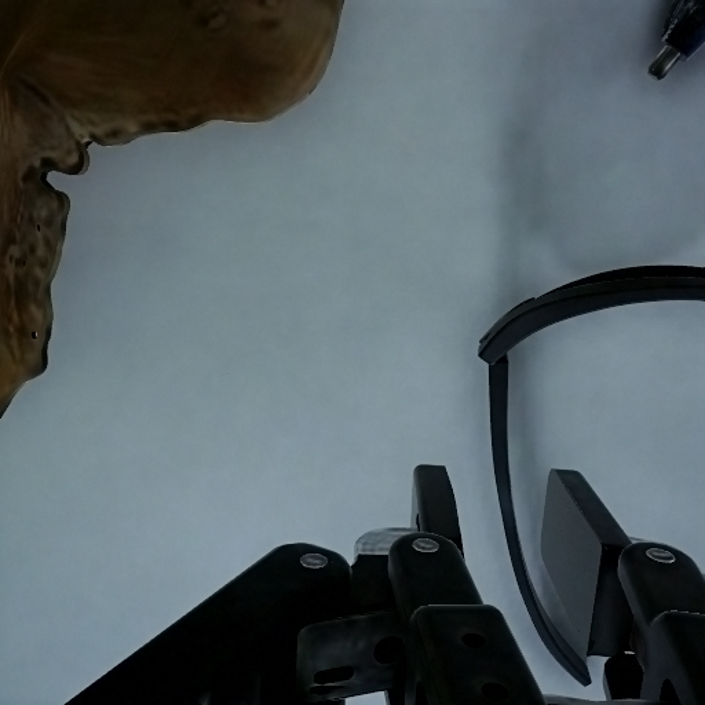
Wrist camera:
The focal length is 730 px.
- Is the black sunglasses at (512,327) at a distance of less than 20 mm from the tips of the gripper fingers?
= no
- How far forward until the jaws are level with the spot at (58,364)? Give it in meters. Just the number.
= 0.079
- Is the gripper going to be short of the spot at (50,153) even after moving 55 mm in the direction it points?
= no
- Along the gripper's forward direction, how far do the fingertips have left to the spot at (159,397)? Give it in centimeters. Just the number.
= 7.5
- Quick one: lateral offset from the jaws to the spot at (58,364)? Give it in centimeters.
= 13.1 to the left
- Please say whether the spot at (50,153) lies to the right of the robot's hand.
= no
